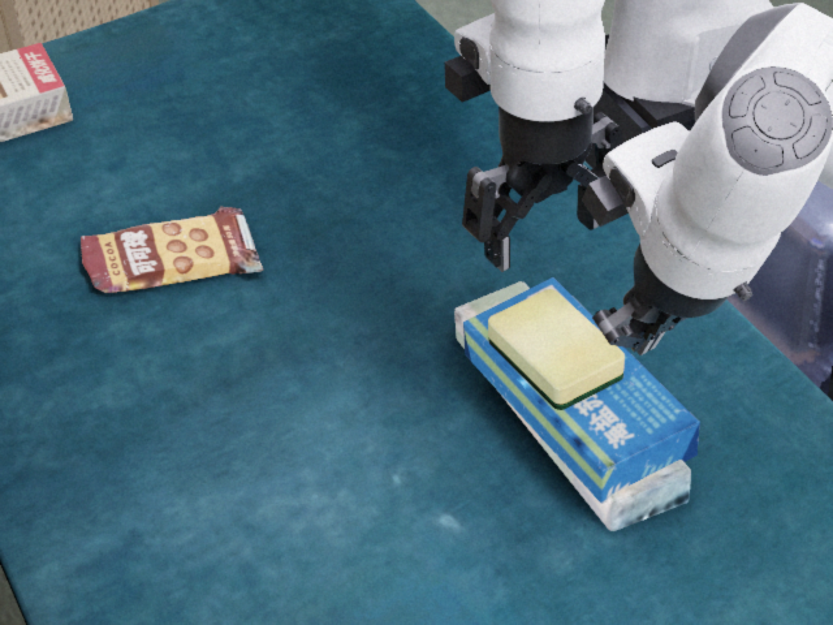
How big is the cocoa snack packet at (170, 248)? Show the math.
Physical span: about 17.3 cm
Edge pixels: (82, 262), (252, 237)
Apparent span = sqrt((252 - 82)^2 + (262 - 237)^2) = 172 px
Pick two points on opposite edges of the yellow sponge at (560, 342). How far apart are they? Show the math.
Physical span: about 7.9 cm
Edge pixels: (524, 380), (586, 317)
Apparent span = sqrt((586 - 524)^2 + (380 - 317)^2) = 88 px
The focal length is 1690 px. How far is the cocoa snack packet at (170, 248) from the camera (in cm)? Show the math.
Distance from the camera = focal length * physical span / apparent span = 1690 * 17.3 / 172 = 170.0 cm
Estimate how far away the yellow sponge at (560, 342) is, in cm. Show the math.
Distance from the camera = focal length * physical span / apparent span = 1690 * 7.9 / 88 = 151.7 cm
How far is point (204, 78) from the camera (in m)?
1.958
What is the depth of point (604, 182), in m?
1.208
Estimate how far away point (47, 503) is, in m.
1.486
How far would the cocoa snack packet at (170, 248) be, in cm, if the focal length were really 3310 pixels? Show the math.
Distance from the camera = focal length * physical span / apparent span = 3310 * 17.3 / 172 = 332.9 cm
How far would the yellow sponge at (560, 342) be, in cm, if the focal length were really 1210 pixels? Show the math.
Distance from the camera = focal length * physical span / apparent span = 1210 * 7.9 / 88 = 108.6 cm
